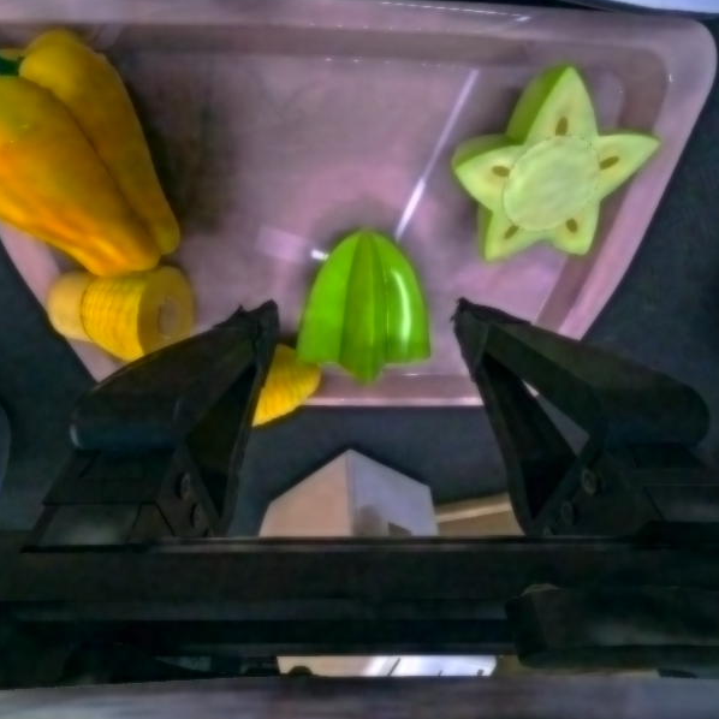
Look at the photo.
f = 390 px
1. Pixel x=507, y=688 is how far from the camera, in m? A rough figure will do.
0.04 m or so.
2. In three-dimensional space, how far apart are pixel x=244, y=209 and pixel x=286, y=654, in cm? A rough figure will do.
Best guess: 13 cm.
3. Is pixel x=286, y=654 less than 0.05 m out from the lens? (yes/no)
No
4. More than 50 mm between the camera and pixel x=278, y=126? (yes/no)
Yes
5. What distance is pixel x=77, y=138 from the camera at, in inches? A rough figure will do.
I'd estimate 3 in.
